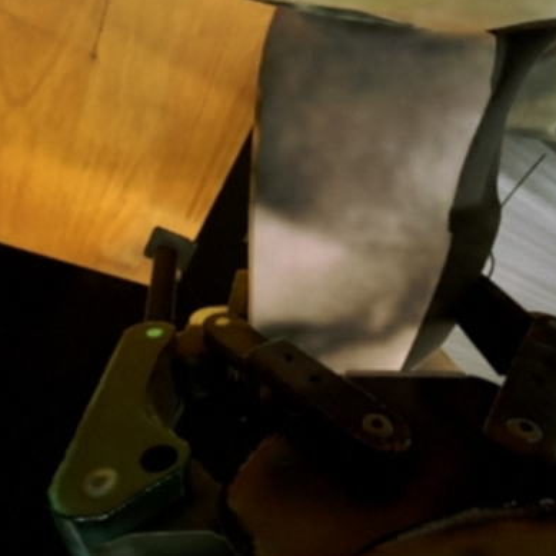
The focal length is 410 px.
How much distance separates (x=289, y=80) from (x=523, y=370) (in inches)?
3.23

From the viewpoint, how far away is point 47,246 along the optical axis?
454 mm

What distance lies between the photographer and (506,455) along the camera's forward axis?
2.81 inches

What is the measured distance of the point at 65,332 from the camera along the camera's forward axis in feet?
1.519

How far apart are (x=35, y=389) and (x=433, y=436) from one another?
43.0 centimetres

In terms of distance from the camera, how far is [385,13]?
0.301ft

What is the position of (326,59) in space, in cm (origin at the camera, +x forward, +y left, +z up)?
(9.4, -1.1, 4.9)

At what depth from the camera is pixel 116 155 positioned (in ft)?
1.301

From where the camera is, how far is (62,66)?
34.2 centimetres

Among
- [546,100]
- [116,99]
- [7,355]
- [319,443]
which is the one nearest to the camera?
[319,443]

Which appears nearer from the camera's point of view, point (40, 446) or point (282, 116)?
point (282, 116)

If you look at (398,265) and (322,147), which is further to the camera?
(398,265)

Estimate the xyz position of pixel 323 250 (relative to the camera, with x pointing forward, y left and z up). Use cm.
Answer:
(10.3, -1.1, 0.7)

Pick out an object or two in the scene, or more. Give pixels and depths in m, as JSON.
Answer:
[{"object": "curved shell", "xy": [366, 205], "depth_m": 0.104}]

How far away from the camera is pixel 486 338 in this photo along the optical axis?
0.464 feet

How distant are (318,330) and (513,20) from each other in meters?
0.088

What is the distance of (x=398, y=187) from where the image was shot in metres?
0.107
